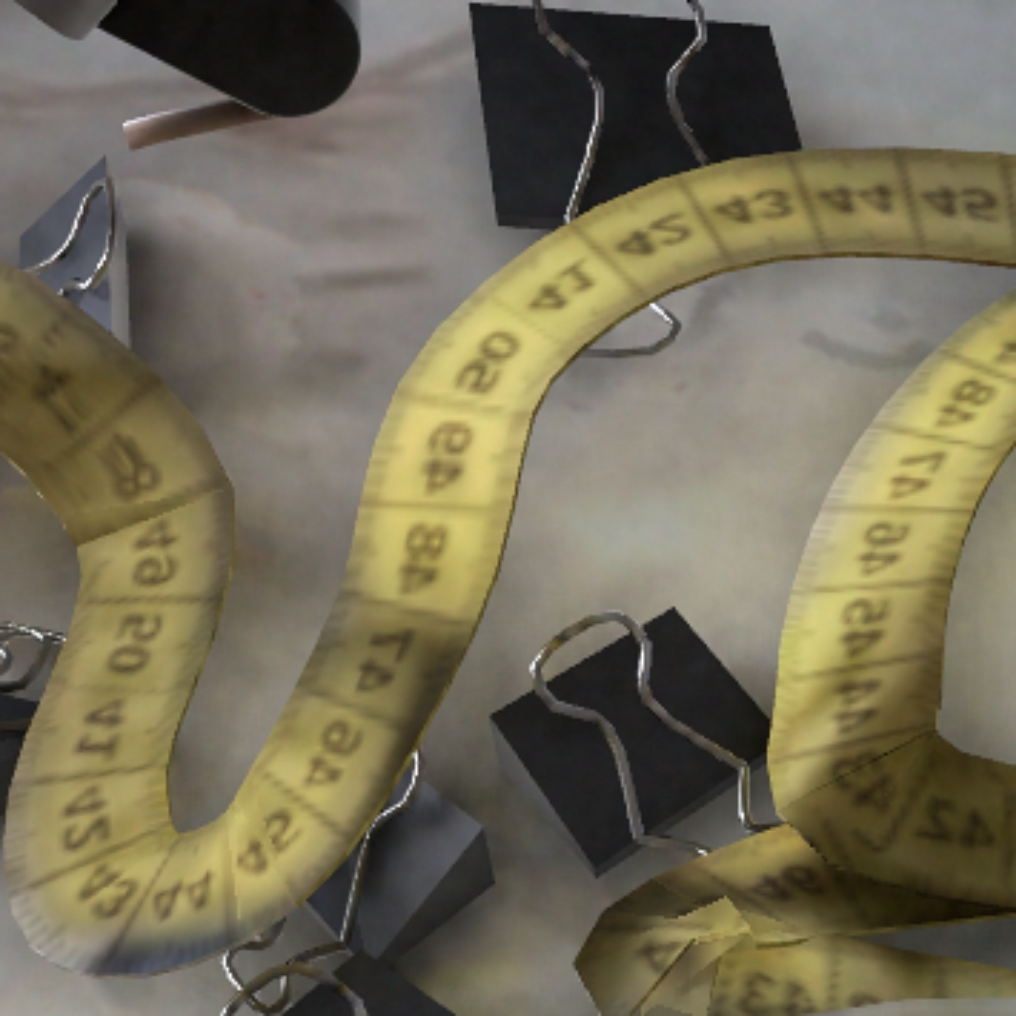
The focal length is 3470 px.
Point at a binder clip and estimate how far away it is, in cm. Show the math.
Position in the image: (671, 696)
Opposite edges: (552, 829), (732, 677)
Span in the image = sqrt((732 - 552)^2 + (829 - 677)^2) = 236 px
True span ≈ 2.4 cm
Distance from the camera = focal length * true span / span in the image = 3470 * 2.4 / 236 = 35.3 cm
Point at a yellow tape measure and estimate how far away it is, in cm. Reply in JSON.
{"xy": [943, 842], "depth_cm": 32.2}
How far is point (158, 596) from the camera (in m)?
0.343
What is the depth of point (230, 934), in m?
0.311
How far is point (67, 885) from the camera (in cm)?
32.6
